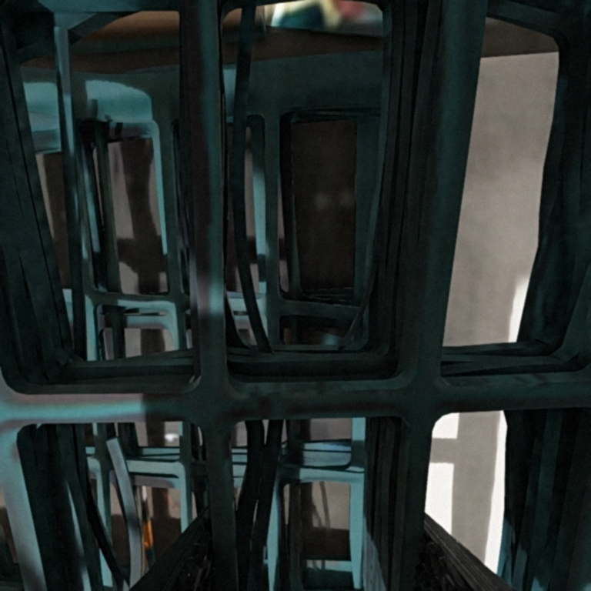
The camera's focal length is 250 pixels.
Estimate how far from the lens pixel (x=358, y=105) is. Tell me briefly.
Approximately 98 millimetres.
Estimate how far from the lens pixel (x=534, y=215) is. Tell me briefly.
Approximately 112 millimetres.
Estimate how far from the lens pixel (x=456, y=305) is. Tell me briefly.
Approximately 118 millimetres.
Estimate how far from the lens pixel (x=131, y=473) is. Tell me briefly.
Approximately 137 millimetres.
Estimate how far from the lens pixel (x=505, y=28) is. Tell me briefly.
Approximately 121 millimetres.
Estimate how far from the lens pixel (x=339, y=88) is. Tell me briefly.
Approximately 97 millimetres.
